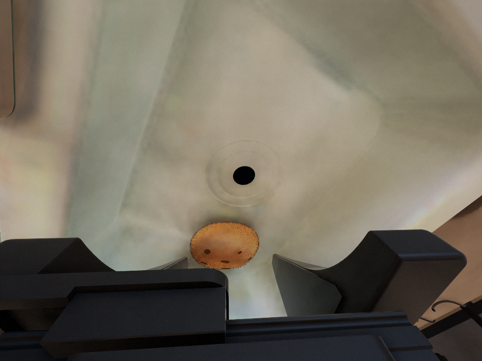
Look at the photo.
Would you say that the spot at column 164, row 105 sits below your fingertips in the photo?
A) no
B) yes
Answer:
A)
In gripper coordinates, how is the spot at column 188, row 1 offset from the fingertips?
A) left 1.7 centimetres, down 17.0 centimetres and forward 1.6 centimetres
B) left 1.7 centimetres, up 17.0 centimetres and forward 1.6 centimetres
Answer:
B)
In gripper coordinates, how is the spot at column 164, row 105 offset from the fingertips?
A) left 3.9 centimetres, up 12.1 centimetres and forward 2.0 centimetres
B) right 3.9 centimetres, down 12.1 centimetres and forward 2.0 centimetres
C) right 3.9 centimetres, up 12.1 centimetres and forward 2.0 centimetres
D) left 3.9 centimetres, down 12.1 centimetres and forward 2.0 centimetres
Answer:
A)
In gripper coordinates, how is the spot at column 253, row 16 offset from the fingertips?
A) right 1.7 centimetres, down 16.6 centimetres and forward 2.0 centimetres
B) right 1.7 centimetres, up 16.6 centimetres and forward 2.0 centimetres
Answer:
B)
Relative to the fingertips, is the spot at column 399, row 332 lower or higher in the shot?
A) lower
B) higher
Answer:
A)
